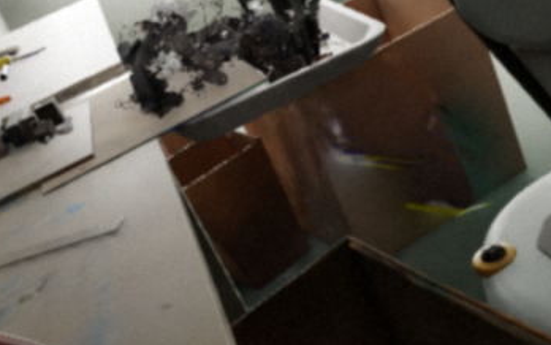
> Depth of the base plate seen at 29,173 from the viewer? No need to be exact. Use a full sentence.
The photo places the base plate seen at 29,173 at a depth of 3 feet.
> Compared with the point at 543,244, is the point at 269,168 farther from the camera?
Yes
> Distance from camera to the bending fixture seen at 21,127: does it exceed 2 feet?
Yes
> Can you tell how far the point at 361,282 is from the camera? No need to be exact. Use a full sentence.
The camera sees the point at 361,282 at a depth of 3 feet.
> What's the depth of the point at 268,179 in this frame? No need to be exact. Use a full sentence.
Along the camera's viewing axis, the point at 268,179 is 6 feet out.
